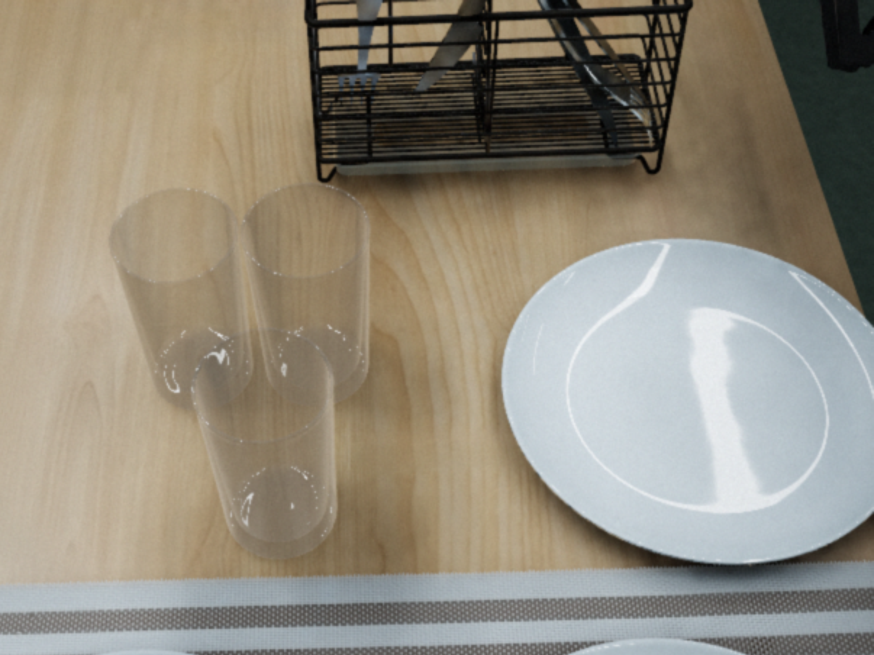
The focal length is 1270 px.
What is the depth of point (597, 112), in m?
0.727
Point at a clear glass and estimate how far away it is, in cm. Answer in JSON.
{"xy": [190, 255], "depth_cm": 65.6}
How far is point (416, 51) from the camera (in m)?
0.842
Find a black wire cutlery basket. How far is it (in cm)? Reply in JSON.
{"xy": [445, 103], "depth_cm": 79.4}
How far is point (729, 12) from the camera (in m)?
0.849
